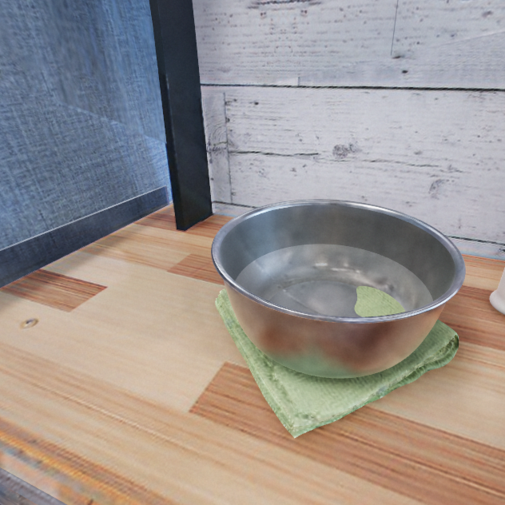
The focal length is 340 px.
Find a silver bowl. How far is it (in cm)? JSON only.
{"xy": [266, 258], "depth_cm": 21.7}
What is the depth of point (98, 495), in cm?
11.8
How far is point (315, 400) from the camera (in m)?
0.15
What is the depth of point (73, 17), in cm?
30.7
